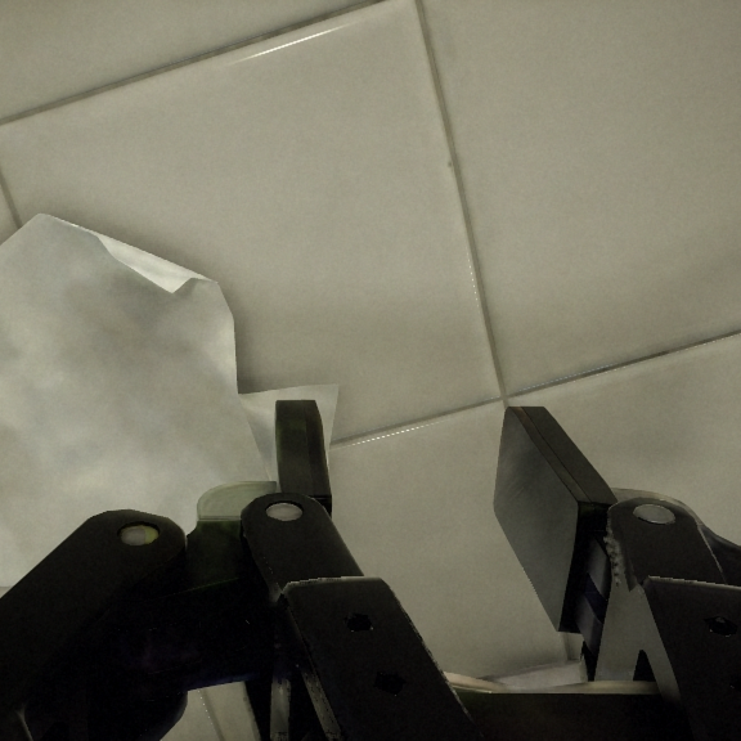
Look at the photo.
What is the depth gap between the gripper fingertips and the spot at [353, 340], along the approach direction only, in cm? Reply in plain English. 9.0 centimetres forward.
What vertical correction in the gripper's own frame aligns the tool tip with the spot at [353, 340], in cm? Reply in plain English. Shift 1.0 centimetres down.
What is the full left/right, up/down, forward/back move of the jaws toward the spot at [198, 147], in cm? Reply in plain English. 3.9 centimetres left, 4.1 centimetres up and 9.0 centimetres forward.
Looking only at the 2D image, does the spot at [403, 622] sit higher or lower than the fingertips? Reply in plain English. The spot at [403, 622] is lower in the 2D image.
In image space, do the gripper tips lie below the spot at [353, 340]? Yes.
